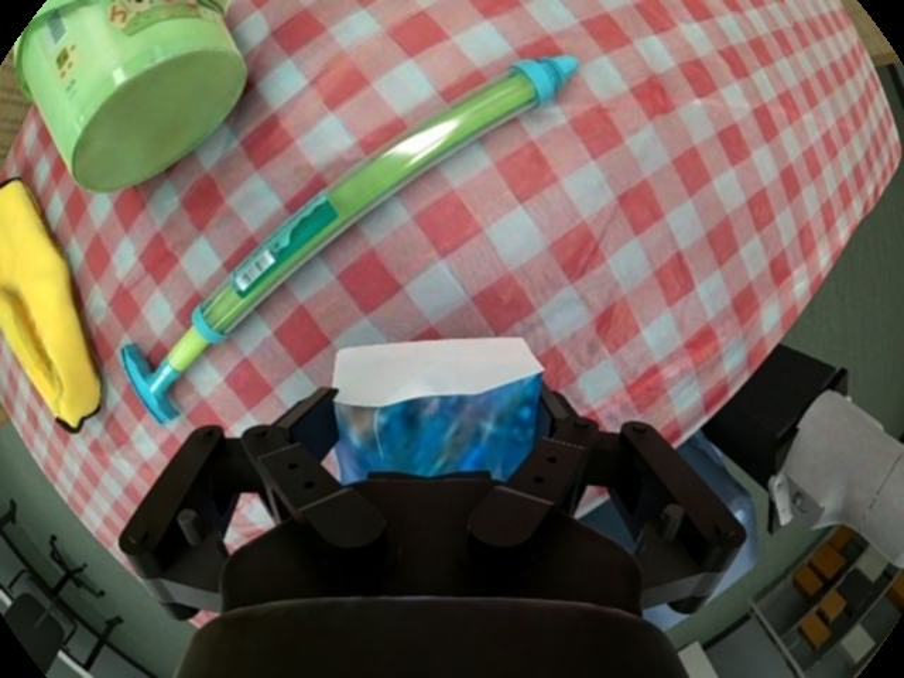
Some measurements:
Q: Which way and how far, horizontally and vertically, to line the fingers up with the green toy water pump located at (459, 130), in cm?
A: It needs 1.6 centimetres right and 12.9 centimetres up.
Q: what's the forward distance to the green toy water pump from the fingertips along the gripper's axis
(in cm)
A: 6.1 centimetres ahead.
